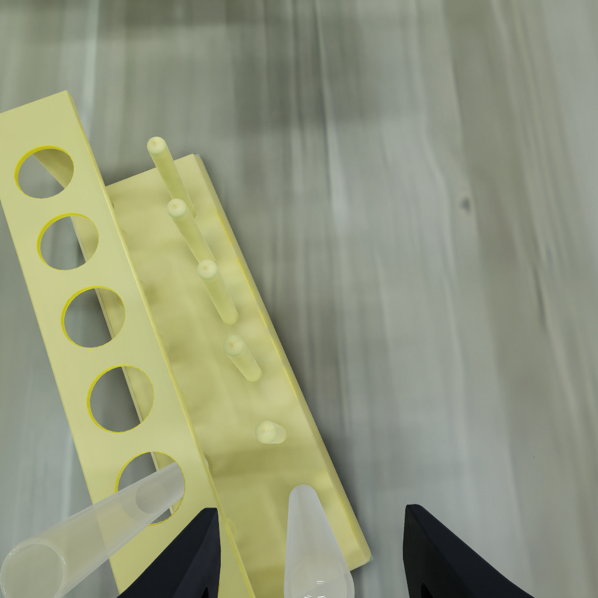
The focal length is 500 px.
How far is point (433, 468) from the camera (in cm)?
24.8
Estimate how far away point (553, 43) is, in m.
0.315
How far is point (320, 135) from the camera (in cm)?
29.8
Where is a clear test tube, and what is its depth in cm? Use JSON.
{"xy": [91, 531], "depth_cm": 11.2}
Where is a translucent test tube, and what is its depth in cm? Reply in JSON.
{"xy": [322, 579], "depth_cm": 9.1}
